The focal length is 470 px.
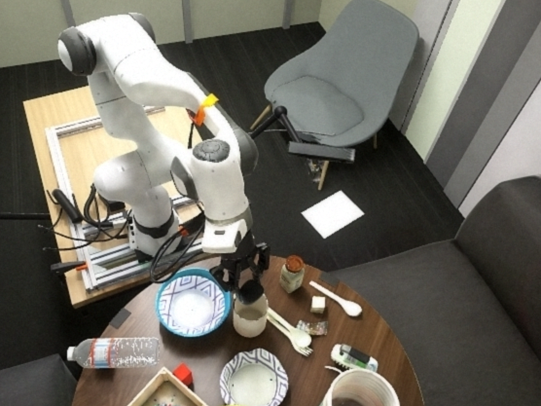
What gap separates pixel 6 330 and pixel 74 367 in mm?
382

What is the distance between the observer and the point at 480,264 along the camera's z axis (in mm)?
2027

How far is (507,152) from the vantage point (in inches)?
90.60

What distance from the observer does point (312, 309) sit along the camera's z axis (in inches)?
45.46

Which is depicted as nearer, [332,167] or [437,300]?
[437,300]

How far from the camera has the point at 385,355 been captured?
111.6 cm

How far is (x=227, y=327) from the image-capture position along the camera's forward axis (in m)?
1.129

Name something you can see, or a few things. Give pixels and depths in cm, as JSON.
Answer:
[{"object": "wooden box", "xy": [164, 392], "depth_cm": 102.1}, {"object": "patterned paper bowl", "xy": [254, 375], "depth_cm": 106.3}, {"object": "spoon", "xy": [297, 333], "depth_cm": 112.2}, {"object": "gray chair", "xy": [353, 108], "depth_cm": 276.6}]

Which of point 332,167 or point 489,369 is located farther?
point 332,167

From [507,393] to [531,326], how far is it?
0.900 feet

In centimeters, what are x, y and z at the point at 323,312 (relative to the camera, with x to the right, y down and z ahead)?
(13.1, 27.1, 117.3)

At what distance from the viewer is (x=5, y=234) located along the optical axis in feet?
7.937

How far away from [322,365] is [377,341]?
0.150 meters

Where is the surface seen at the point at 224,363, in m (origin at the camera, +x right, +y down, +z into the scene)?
(-0.107, 0.369, 1.076)

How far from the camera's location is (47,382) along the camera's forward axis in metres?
1.659

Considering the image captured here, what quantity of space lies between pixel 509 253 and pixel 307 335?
1.144m

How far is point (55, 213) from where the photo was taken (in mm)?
1598

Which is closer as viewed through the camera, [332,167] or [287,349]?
[287,349]
